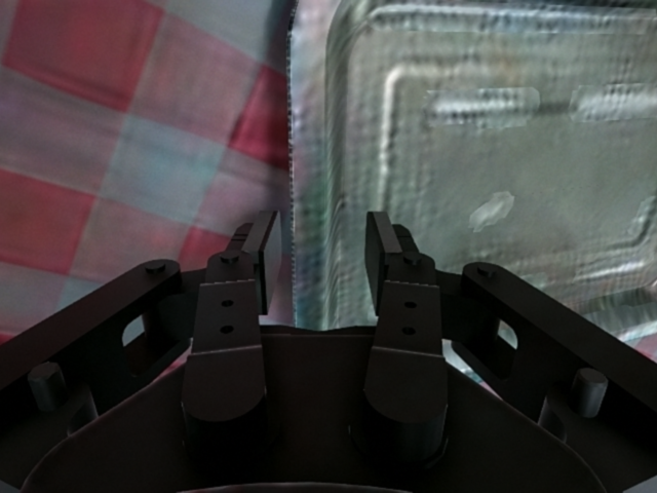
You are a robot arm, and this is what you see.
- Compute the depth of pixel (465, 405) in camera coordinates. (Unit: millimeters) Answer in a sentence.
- From the viewpoint of this photo, pixel (465, 405) is 72 mm away.
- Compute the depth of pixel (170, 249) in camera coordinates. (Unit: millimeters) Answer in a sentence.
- From the viewpoint of this photo, pixel (170, 249) is 155 mm away.
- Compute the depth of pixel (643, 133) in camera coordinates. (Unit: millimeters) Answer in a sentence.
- From the viewpoint of this photo, pixel (643, 133) is 206 mm away.
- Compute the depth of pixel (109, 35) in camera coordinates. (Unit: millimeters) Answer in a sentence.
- From the viewpoint of this photo, pixel (109, 35) is 122 mm away.
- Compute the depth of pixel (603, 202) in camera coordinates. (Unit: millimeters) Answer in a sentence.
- From the viewpoint of this photo, pixel (603, 202) is 217 mm away.
